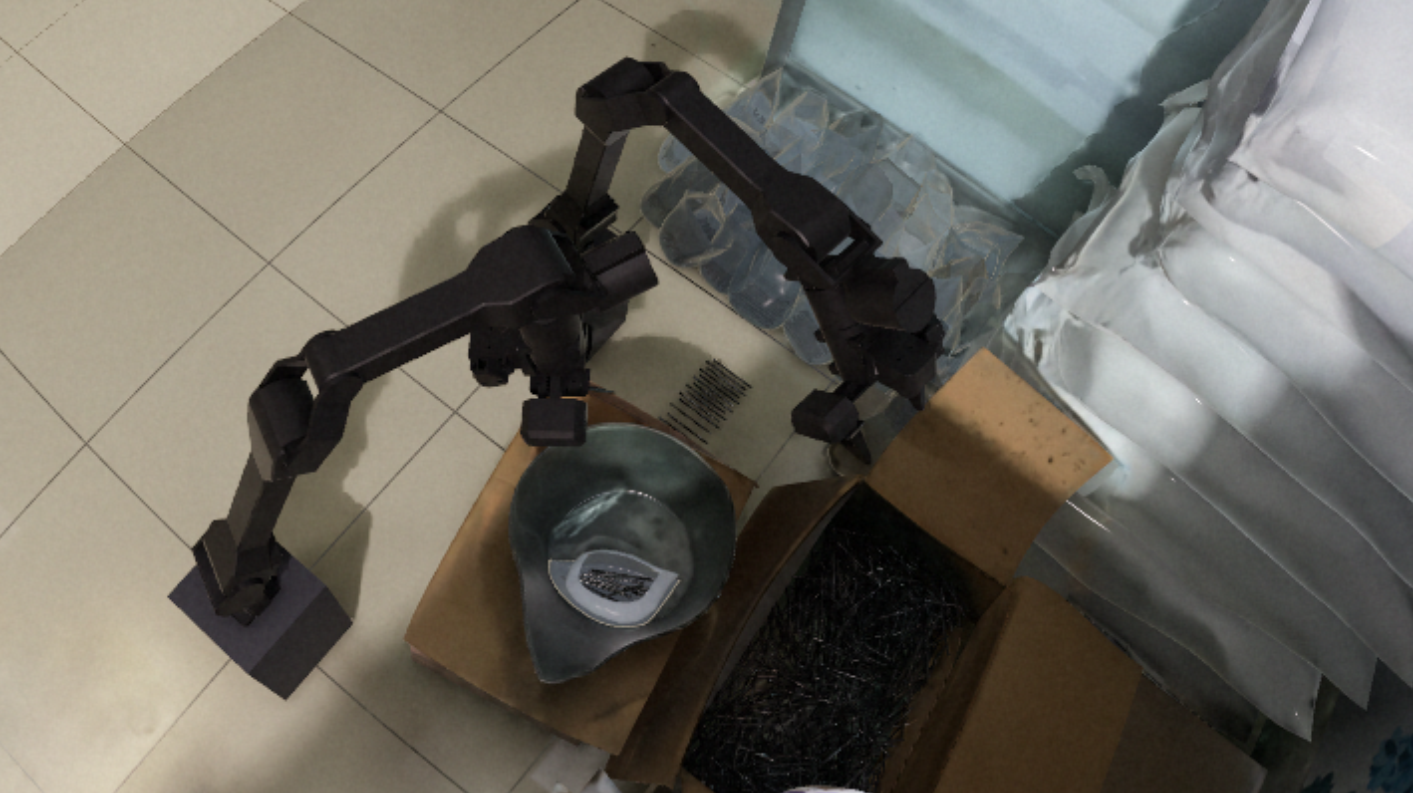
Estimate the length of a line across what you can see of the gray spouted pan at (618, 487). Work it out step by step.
Actual size ≈ 25.1 cm
Edge pixels: (520, 583), (725, 483)
Apparent size = √((725 - 520)² + (583 - 483)²) = 228 px
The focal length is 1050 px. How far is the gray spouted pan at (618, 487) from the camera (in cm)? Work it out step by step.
Distance from the camera = focal length × actual size / apparent size = 1050 × 25.1 / 228 = 115.6 cm
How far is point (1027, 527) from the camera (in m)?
1.228
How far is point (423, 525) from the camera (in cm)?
140.6
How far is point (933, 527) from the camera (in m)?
1.240
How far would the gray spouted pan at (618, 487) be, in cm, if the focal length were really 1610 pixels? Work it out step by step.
Distance from the camera = focal length × actual size / apparent size = 1610 × 25.1 / 228 = 177.2 cm
